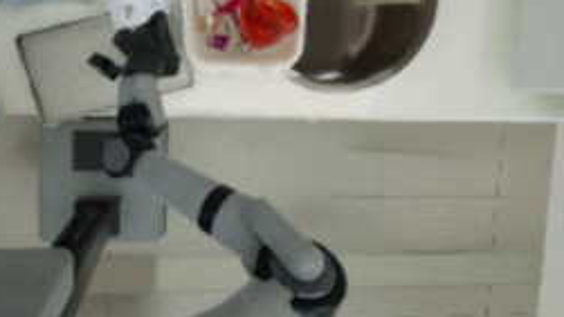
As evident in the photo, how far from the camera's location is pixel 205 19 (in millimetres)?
672

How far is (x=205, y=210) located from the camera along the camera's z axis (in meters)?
0.45

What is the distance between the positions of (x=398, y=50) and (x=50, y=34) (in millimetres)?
703

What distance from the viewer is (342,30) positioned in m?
0.94

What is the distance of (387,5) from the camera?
92.2cm

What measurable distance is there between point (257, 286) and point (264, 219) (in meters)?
0.07

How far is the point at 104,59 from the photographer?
1.839 feet

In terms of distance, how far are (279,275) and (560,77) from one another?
0.72m

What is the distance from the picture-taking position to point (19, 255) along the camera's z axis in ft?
1.92

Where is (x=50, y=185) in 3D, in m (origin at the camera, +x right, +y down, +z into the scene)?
(-0.860, 0.099, 1.275)

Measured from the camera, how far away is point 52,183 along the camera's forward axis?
1276 mm

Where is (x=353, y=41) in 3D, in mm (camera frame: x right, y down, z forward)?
(153, -283, 945)

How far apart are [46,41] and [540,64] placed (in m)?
0.95

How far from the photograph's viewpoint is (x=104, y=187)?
1.33 meters

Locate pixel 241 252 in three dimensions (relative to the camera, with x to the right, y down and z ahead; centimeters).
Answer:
(-5.3, 10.2, 43.7)

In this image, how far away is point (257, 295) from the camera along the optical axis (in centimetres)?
35.9
